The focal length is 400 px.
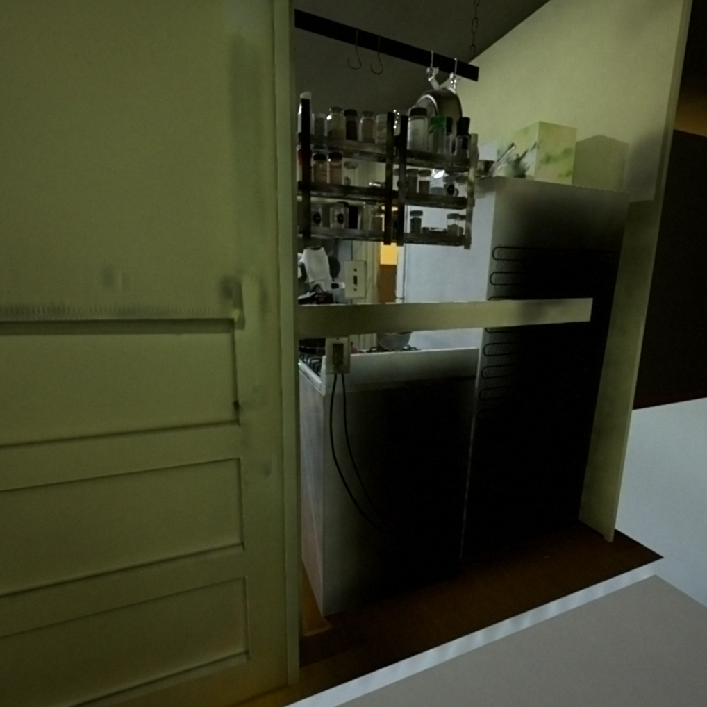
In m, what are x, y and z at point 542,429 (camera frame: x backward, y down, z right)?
(-1.811, 0.347, 0.863)

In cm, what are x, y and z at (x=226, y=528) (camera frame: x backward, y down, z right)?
(-111.5, 49.1, -35.6)

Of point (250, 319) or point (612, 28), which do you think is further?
point (612, 28)

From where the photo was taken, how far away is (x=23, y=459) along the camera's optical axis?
88.0cm

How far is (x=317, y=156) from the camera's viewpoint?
1170mm

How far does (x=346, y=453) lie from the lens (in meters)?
1.399

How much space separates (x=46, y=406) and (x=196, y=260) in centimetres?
47.3

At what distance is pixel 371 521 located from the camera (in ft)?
4.777

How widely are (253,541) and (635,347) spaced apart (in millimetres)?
1781

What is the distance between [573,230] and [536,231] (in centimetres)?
19.6

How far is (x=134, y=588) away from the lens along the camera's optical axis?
1.022m

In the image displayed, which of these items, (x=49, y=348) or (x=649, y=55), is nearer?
(x=49, y=348)

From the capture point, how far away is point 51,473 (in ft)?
2.969

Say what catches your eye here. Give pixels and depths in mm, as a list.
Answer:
- glass jar [337,119]: 1175 mm
- green capped spice bottle [439,130]: 1275 mm

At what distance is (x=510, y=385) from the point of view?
1681 millimetres

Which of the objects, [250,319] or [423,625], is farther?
[423,625]

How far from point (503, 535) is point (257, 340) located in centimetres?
154.8

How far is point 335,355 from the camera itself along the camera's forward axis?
127.2 cm
